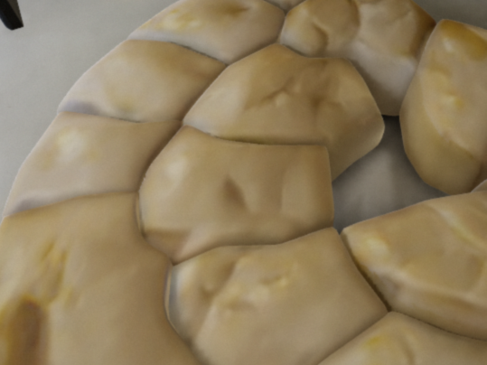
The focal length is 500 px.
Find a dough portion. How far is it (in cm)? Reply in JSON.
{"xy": [277, 111], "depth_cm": 15.7}
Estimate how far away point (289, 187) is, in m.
0.145
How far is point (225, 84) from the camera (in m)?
0.167
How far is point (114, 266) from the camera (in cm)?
13.2
